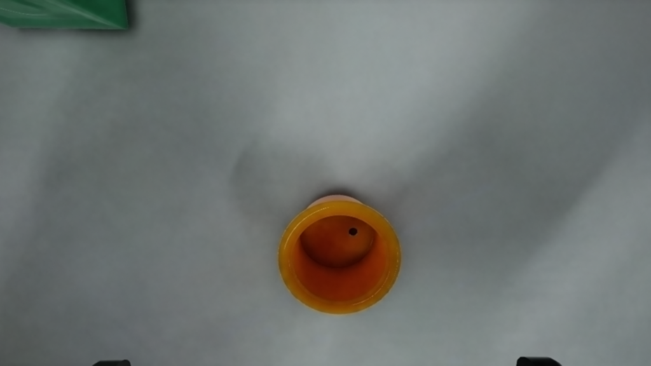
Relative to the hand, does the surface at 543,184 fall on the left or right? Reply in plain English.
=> With the gripper as reference, the surface at 543,184 sits to the right.
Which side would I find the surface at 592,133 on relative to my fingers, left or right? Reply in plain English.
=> The lateral correction needed for the surface at 592,133 is to the right.
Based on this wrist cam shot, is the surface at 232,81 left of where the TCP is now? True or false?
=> True.
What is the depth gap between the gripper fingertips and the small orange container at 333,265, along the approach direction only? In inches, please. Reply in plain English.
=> Counting only the direction the gripper points, the small orange container at 333,265 is ahead of the jaw tips by 2.6 inches.
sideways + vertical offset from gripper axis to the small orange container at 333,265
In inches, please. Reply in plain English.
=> Aligning the claw with the small orange container at 333,265 in the gripper frame takes 0.2 inches right and 0.5 inches down.
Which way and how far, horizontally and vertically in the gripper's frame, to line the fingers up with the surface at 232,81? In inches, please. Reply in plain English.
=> Aligning the claw with the surface at 232,81 in the gripper frame takes 1.8 inches left and 3.2 inches up.
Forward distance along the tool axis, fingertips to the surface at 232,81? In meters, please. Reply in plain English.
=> Moving straight along its axis, the tool tip reaches the level of the surface at 232,81 after 0.072 meters.
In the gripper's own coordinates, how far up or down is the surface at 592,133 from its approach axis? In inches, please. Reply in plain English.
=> In the end effector's frame, the vertical correction needed to align with the surface at 592,133 is 2.2 inches up.
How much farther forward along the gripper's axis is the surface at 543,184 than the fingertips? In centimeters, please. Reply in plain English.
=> Along the gripper's pointing direction, the surface at 543,184 lies ahead of the fingertips by 7.1 centimeters.
